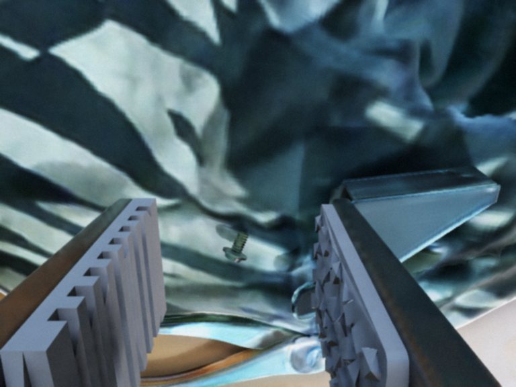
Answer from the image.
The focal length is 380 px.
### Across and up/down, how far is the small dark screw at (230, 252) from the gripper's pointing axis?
To line the gripper up with the small dark screw at (230, 252) in its own frame, it should move 0.6 centimetres to the left and 3.2 centimetres down.

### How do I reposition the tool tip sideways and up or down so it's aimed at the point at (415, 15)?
The move is 5.4 centimetres to the right and 4.8 centimetres up.

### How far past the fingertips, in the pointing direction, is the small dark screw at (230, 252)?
It's 6.0 centimetres.

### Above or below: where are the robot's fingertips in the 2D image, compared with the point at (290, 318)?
In the 2D image, the robot's fingertips are above the point at (290, 318).

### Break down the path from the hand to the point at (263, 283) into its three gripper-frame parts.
The point at (263, 283) is 0.7 centimetres to the right, 5.4 centimetres down and 7.4 centimetres forward.

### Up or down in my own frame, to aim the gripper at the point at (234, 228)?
In the gripper's frame, the vertical direction toward the point at (234, 228) is down.

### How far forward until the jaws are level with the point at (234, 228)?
Still 6.8 centimetres.

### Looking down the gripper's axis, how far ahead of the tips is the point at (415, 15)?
About 6.8 centimetres along the axis.

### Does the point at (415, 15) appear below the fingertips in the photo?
No.

